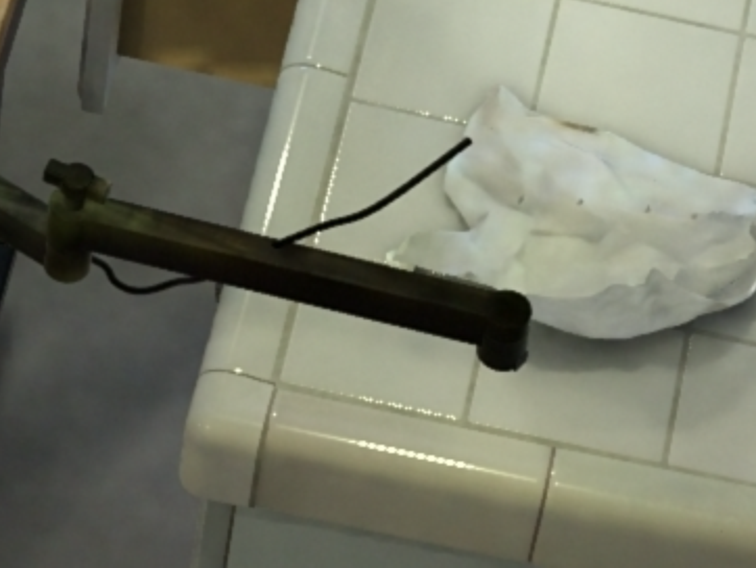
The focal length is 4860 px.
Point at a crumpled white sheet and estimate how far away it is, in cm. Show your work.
Position in the image: (606, 205)
Edge pixels: (445, 175), (747, 298)
Size in the image = √((747 - 445)² + (298 - 175)²) = 326 px
Real size ≈ 18.6 cm
Distance = focal length · real size / size in the image = 4860 · 18.6 / 326 = 277.3 cm
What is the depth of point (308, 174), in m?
2.740
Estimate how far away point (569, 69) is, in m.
2.819
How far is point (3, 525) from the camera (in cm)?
366.4
